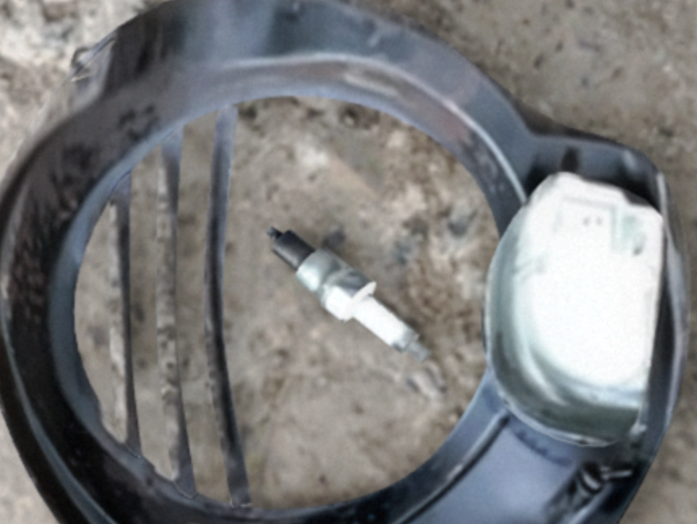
distance from camera to the whitish oval cover near (592, 260): 715 mm
the point at (407, 326) range from camera: 732 mm
camera range to the spark plug near (342, 292): 732 mm
real distance the point at (417, 510) to the whitish oval cover near (592, 260): 120 mm
